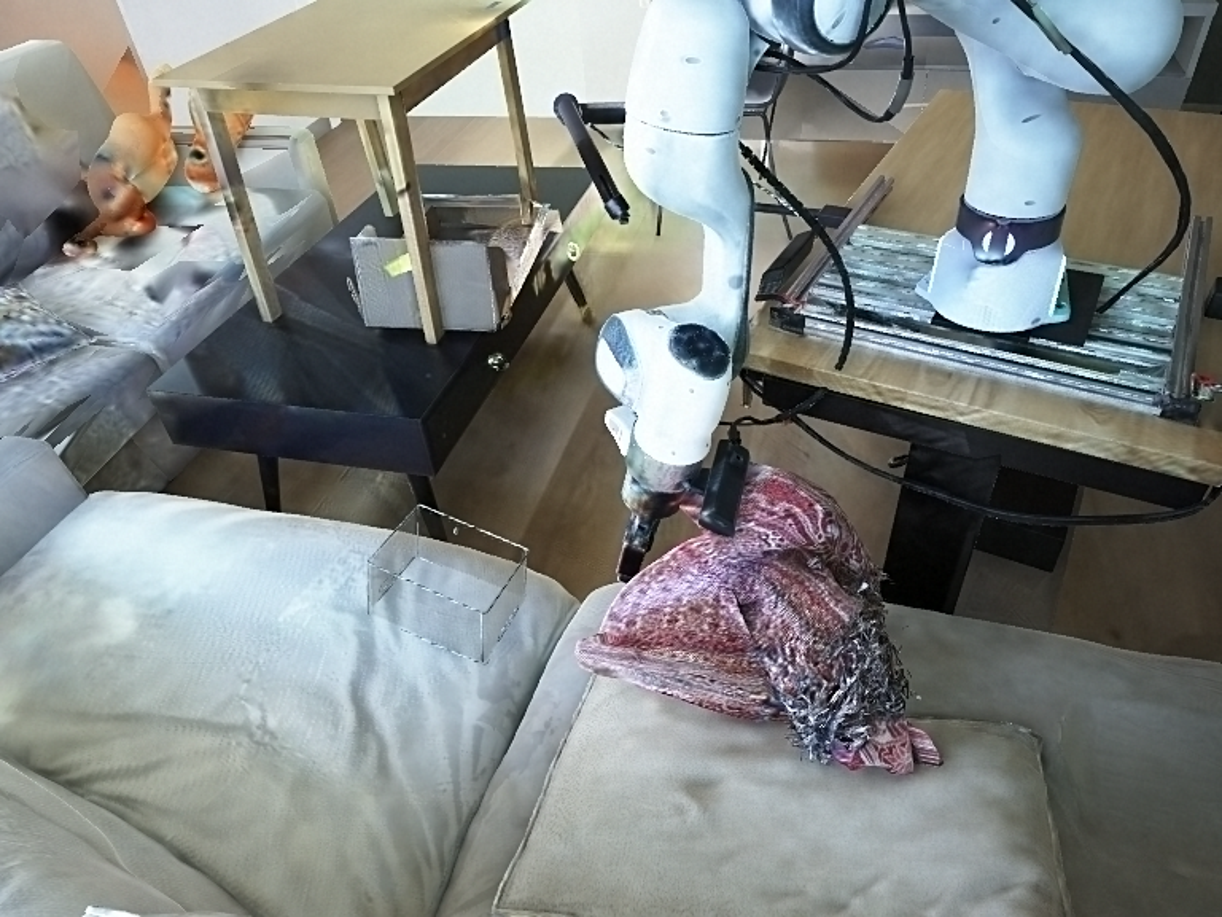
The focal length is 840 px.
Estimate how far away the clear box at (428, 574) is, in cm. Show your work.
Real size: about 22.7 cm
Endpoints: (374, 552), (517, 611)
Size in the image = sqrt((517 - 374)^2 + (611 - 552)^2) = 155 px
Distance from the camera = focal length * real size / size in the image = 840 * 22.7 / 155 = 123.0 cm
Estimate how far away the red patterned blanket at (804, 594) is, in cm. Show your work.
Real size: about 27.4 cm
Endpoints: (752, 720), (841, 507)
Size in the image = sqrt((841 - 752)^2 + (720 - 507)^2) = 231 px
Distance from the camera = focal length * real size / size in the image = 840 * 27.4 / 231 = 99.6 cm
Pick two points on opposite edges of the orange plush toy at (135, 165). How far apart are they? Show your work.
Real size: about 22.8 cm
Endpoints: (96, 152), (169, 176)
Size in the image = sqrt((169 - 96)^2 + (176 - 152)^2) = 77 px
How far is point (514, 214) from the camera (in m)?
2.100
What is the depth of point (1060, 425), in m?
0.979
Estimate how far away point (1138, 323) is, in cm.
110.9
